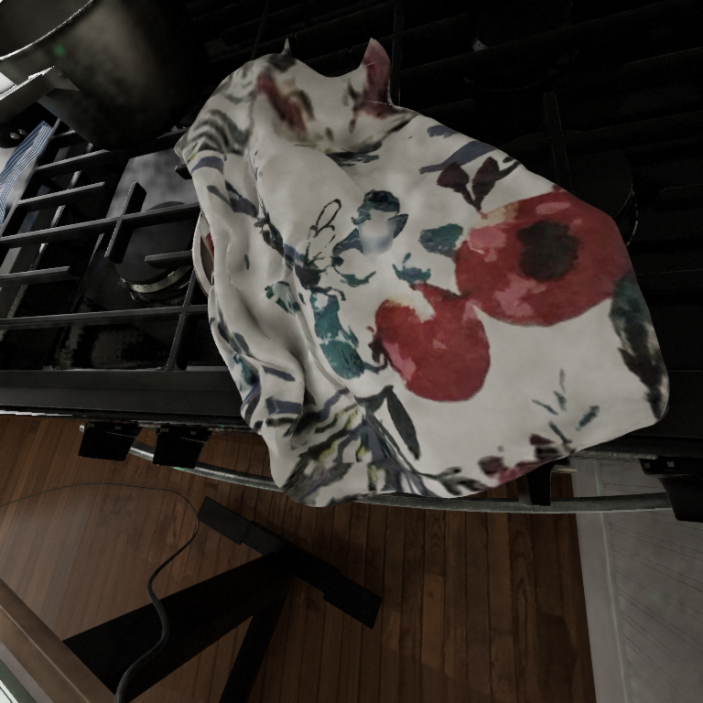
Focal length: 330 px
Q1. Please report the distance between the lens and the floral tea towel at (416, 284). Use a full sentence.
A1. Looking through the camera, the floral tea towel at (416, 284) is about 132 mm away.

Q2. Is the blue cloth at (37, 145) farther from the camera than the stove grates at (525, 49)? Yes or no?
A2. yes

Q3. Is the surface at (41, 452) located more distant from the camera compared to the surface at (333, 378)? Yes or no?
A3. yes

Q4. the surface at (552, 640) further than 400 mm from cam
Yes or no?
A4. yes

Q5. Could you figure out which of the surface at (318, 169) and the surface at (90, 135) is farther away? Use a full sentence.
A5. Checking the surface at (318, 169) against the surface at (90, 135), the farther from the camera turns out to be the surface at (90, 135).

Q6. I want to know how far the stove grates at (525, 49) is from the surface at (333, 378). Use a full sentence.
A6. From the stove grates at (525, 49) to the surface at (333, 378) it is 283 mm.

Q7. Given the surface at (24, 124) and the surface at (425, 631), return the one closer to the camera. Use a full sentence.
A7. Depth-wise, of the surface at (24, 124) and the surface at (425, 631), the nearer is the surface at (24, 124).

